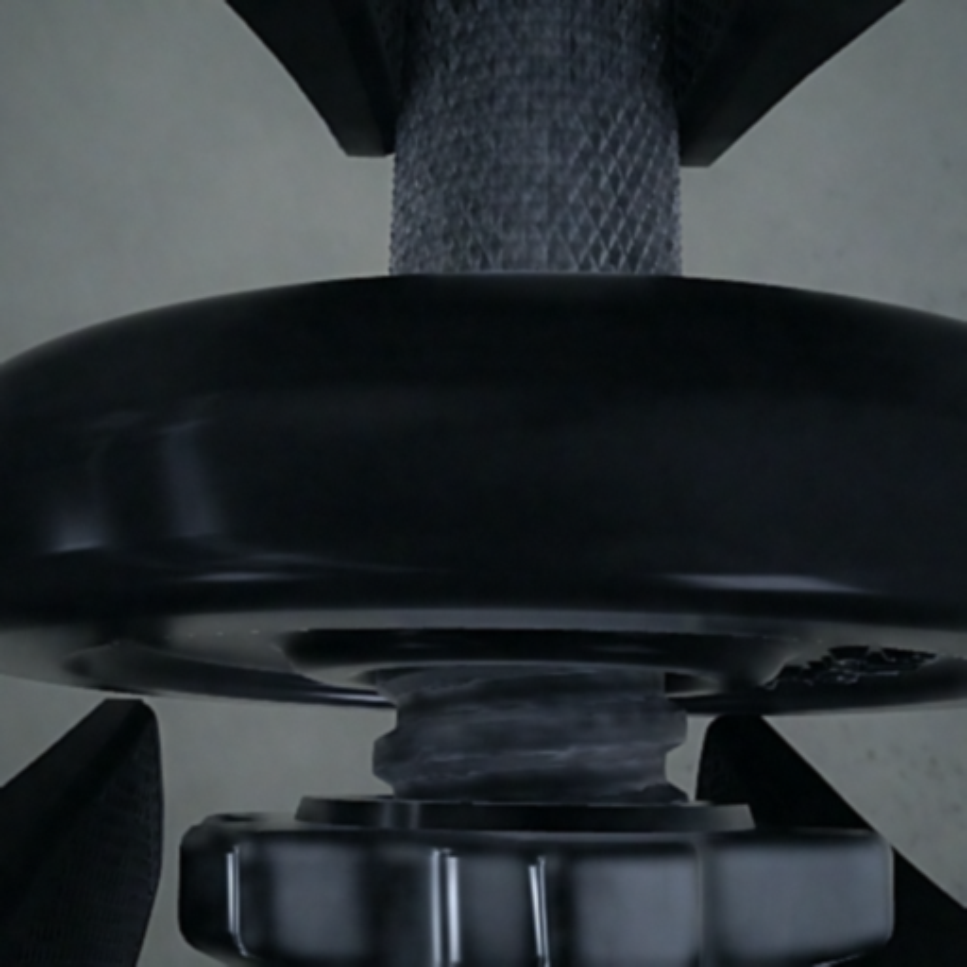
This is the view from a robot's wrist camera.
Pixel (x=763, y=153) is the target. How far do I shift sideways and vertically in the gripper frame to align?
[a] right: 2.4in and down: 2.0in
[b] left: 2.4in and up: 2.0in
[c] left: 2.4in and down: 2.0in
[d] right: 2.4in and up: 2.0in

d

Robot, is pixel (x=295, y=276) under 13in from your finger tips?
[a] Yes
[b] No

a

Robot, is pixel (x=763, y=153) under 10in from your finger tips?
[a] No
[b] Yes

b

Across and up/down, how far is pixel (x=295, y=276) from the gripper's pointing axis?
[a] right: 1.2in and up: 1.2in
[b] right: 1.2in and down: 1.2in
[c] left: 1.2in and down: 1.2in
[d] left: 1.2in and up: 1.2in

d

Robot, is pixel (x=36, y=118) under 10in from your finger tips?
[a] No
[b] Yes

b

